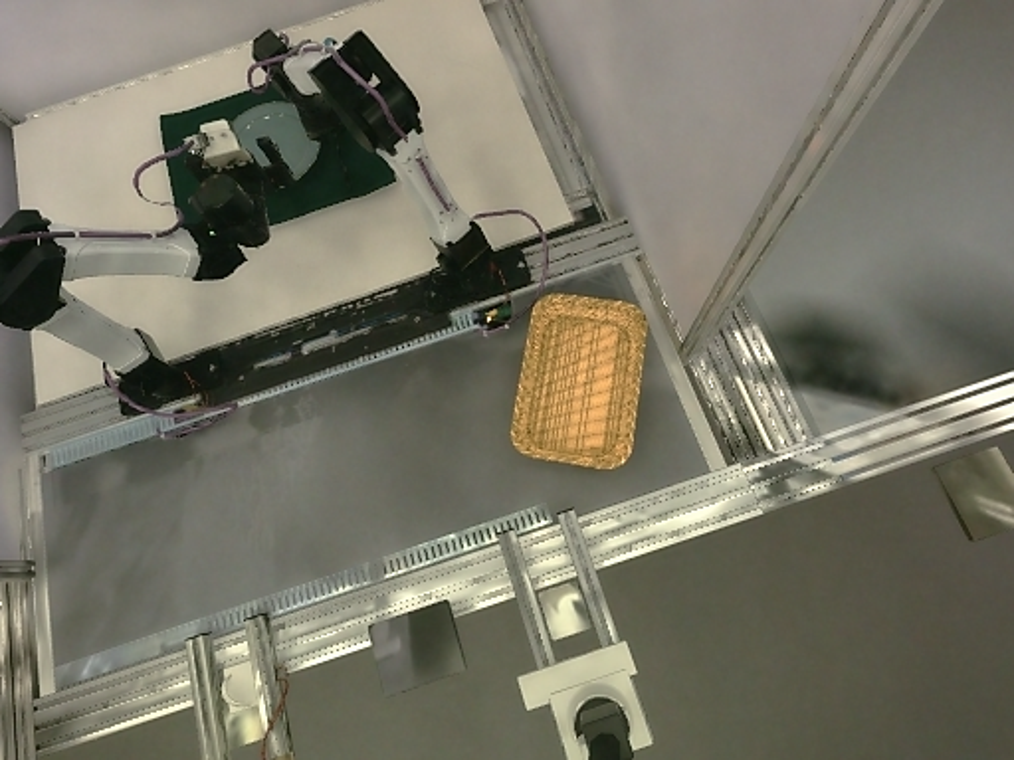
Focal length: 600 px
In the real world, how wide is the wicker basket at 585,414 (millimetres)? Return JSON.
=> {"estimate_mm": 203}
At what distance from the camera does the wicker basket at 585,414 appear (millimetres)? Return JSON.
=> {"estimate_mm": 1056}
length the wicker basket at 585,414 please
Use millimetres. Return JSON.
=> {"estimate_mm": 295}
